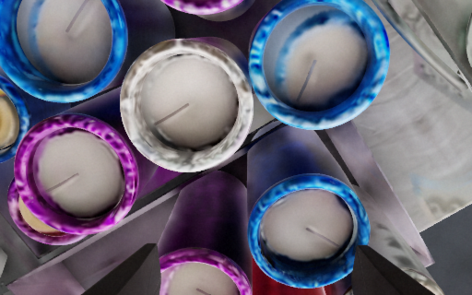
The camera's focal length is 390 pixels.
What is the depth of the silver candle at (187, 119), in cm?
14.8
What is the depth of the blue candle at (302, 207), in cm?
16.5
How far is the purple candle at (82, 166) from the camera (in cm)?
15.6
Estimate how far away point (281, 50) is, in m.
0.151
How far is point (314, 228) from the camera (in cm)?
17.0
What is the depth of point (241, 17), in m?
0.243
